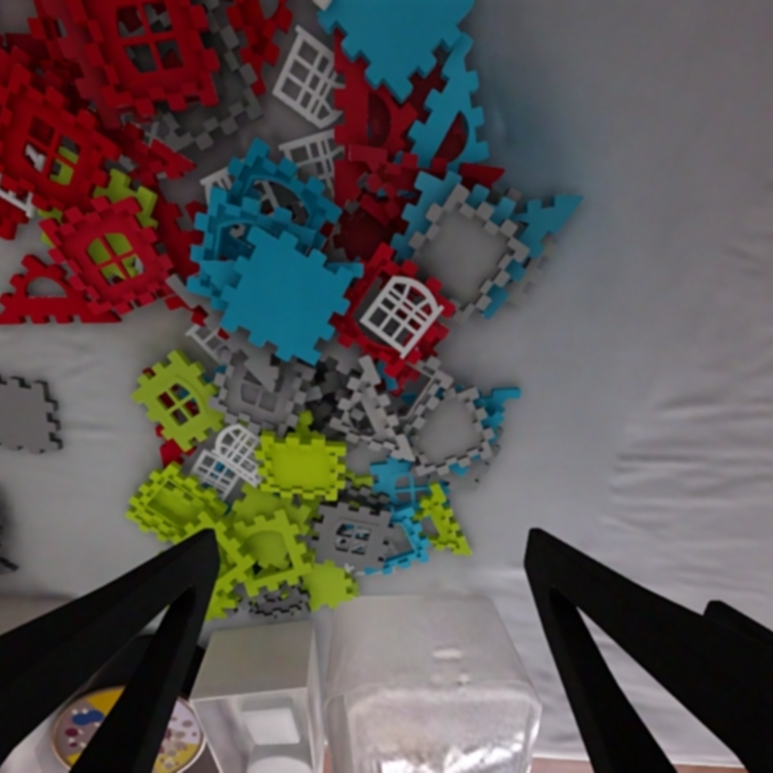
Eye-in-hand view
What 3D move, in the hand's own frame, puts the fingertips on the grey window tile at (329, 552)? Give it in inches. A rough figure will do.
1in to the left, 4in down and 5in forward
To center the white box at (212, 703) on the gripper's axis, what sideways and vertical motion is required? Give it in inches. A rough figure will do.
5in to the left and 10in down
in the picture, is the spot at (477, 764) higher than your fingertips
No
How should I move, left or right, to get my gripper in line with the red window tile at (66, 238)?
Left
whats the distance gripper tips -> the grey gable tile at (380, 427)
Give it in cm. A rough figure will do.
11cm
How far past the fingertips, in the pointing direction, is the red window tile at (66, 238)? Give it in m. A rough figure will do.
0.11m
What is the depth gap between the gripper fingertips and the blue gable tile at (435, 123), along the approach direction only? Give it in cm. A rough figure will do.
12cm
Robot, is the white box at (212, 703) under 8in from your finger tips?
No
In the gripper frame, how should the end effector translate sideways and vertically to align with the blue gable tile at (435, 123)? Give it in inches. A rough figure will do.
1in to the right and 5in up
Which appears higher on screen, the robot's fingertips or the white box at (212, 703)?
The robot's fingertips
